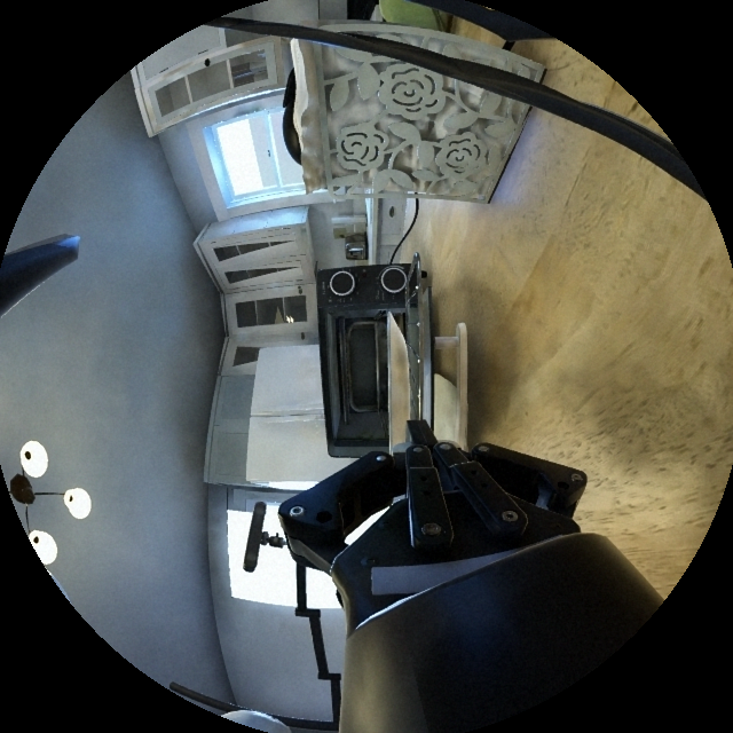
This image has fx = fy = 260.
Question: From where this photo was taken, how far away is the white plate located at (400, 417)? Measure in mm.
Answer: 208 millimetres

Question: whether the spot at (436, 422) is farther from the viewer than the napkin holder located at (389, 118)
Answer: Yes

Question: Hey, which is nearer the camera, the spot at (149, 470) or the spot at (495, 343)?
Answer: The spot at (495, 343)

